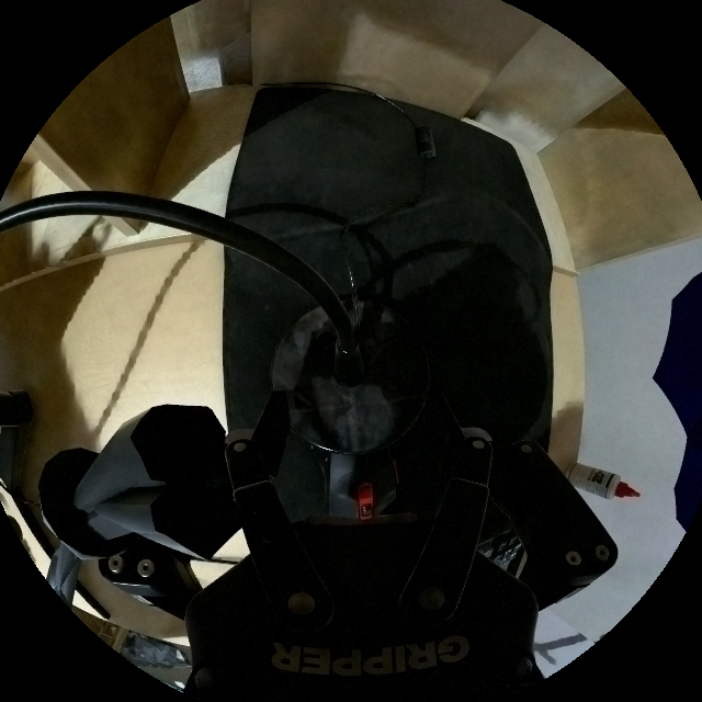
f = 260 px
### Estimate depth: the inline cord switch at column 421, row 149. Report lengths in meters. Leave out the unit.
0.234

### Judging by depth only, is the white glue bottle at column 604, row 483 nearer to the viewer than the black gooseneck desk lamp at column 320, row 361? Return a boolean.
False

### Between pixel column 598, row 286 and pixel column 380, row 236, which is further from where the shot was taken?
pixel column 598, row 286

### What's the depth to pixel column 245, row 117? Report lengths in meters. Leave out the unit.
0.200

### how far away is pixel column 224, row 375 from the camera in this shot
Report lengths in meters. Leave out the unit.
0.207

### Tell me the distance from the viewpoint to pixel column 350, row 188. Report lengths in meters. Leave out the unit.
0.214

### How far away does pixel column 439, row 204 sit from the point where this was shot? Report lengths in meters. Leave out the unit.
0.236

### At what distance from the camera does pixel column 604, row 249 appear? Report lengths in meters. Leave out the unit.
0.237

